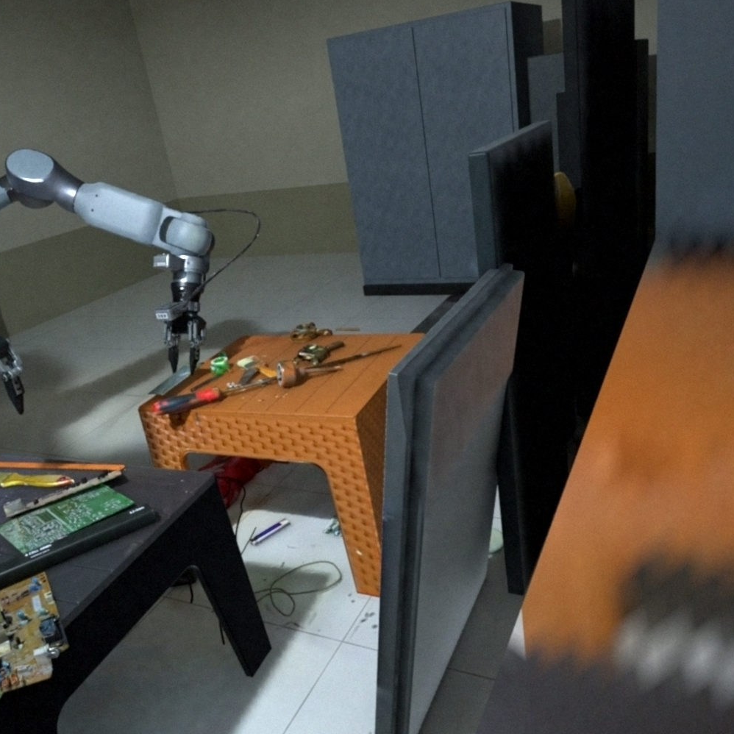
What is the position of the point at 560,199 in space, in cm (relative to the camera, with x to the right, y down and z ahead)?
(42.5, -36.7, 150.5)

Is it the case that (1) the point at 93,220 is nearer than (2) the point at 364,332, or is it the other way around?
(1) the point at 93,220

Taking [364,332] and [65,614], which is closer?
[65,614]

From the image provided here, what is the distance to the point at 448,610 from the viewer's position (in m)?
1.05

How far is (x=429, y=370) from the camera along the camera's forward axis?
2.440 ft

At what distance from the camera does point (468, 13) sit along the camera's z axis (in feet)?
8.56

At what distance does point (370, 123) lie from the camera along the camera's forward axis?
9.640 ft

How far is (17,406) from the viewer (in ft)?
3.41

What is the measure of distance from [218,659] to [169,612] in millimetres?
192

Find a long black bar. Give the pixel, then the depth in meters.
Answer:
(56, 557), 0.917 meters

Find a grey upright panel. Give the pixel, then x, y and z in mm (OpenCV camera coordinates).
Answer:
(462, 375), at (116, 10, 829)

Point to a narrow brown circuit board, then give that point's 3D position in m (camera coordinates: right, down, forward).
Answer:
[11,510], at (-0.543, 0.220, 1.045)

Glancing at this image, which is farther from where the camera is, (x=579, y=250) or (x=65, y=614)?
(x=579, y=250)

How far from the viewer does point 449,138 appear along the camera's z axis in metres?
2.82

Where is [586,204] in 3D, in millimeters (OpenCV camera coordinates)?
(541, -399, 1689)

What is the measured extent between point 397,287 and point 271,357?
5.598 ft

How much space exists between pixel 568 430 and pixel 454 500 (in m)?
0.85

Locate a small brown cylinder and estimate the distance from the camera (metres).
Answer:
(284,379), 1.351 metres

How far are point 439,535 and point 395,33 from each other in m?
2.42

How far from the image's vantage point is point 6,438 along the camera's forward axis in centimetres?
232.7

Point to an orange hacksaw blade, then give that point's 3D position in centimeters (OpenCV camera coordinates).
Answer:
(17,465), at (-62.7, 17.6, 122.7)

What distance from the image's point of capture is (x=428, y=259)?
10.085ft
